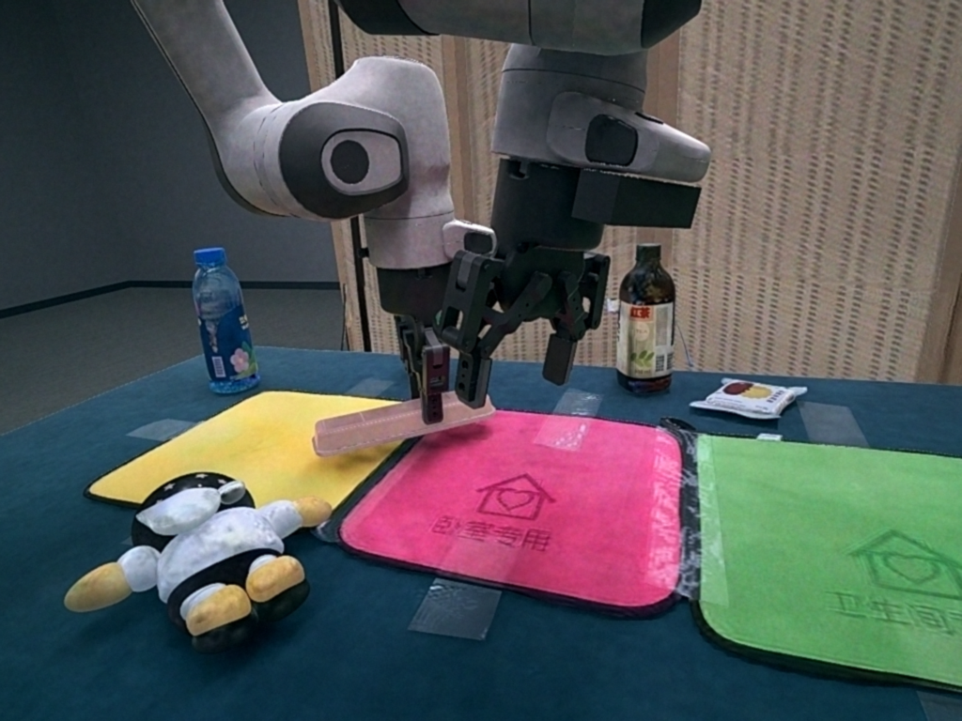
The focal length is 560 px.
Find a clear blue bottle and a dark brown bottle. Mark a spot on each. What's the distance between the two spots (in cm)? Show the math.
Clear blue bottle: pixel (218, 312), depth ~ 79.2 cm
Dark brown bottle: pixel (650, 299), depth ~ 68.3 cm
Offset across the image ~ 58.3 cm
Depth offset = 79.2 - 68.3 = 10.9 cm
Distance = sqrt(offset across the image**2 + depth offset**2) = sqrt(58.3**2 + 10.9**2) = 59.3 cm
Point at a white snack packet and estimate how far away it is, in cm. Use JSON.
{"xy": [727, 399], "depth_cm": 66.2}
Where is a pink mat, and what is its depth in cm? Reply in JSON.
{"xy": [465, 498], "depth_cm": 52.4}
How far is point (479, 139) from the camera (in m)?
1.351
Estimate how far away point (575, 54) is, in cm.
29.5
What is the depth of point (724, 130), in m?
1.033
